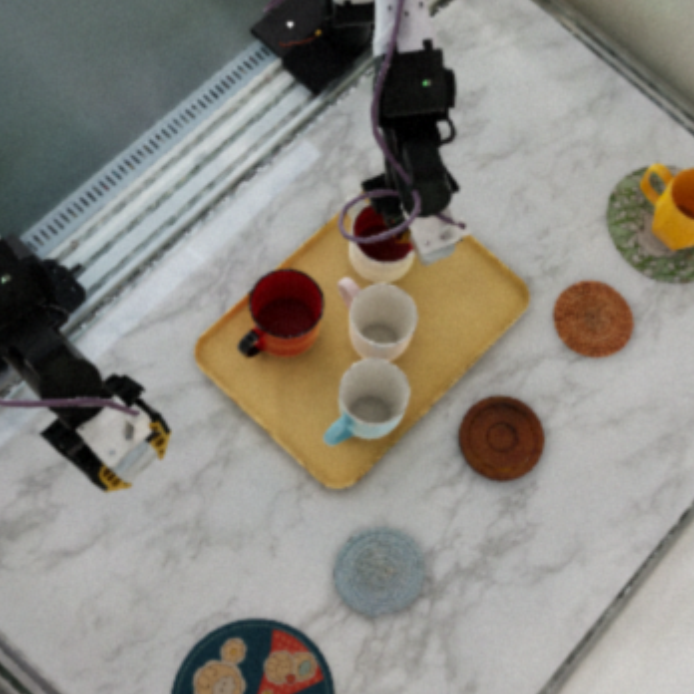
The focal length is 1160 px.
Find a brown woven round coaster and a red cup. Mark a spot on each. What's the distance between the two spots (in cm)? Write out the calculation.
Brown woven round coaster: at (583, 320), depth ≈ 154.2 cm
Red cup: at (282, 302), depth ≈ 147.6 cm
Offset in the image plane ≈ 39.0 cm
Depth offset = 154.2 - 147.6 = 6.6 cm
Straight-line distance = √(offset in the image plane² + depth offset²) = √(39.0² + 6.6²) = 39.6 cm
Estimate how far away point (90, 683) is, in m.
1.303
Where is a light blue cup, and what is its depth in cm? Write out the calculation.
Pixel: (385, 401)
Opposite edges: (360, 436), (384, 360)
Apparent size = √((384 - 360)² + (436 - 360)²) = 80 px
Real size ≈ 9.6 cm
Distance = focal length · real size / apparent size = 1160 · 9.6 / 80 = 139.2 cm
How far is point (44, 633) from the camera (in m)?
1.313
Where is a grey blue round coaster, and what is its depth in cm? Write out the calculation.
Pixel: (387, 557)
Opposite edges: (339, 592), (420, 551)
Apparent size = √((420 - 339)² + (592 - 551)²) = 91 px
Real size ≈ 10.8 cm
Distance = focal length · real size / apparent size = 1160 · 10.8 / 91 = 137.7 cm
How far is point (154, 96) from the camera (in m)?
1.559
